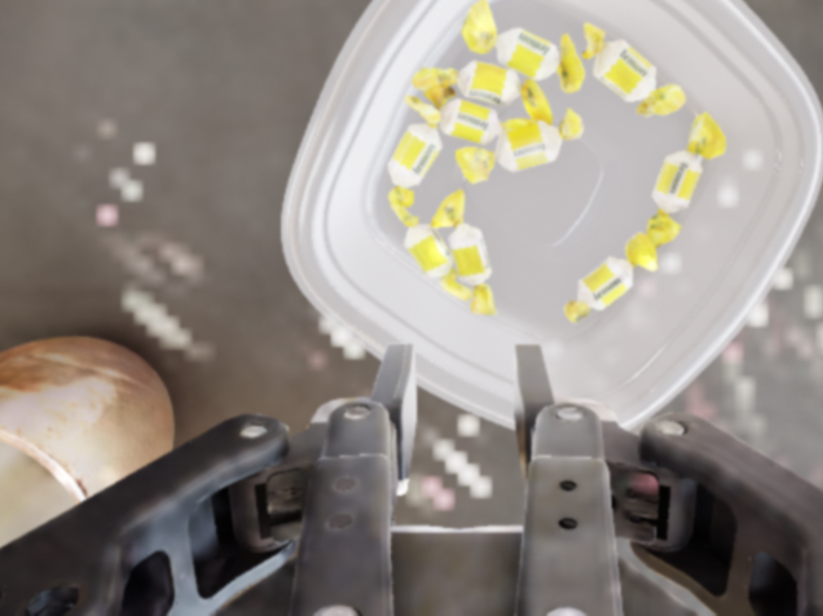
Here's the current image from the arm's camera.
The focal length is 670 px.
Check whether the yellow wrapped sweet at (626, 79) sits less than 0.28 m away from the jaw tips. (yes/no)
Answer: yes
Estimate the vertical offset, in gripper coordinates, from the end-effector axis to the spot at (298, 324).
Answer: 0.035 m down
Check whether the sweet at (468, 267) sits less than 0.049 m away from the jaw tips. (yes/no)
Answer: no
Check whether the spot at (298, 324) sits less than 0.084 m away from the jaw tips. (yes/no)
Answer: no
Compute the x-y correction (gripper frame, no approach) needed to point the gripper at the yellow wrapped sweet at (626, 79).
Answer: 0.062 m right / 0.073 m up
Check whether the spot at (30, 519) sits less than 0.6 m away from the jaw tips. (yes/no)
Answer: yes
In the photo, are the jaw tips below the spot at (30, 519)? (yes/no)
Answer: no
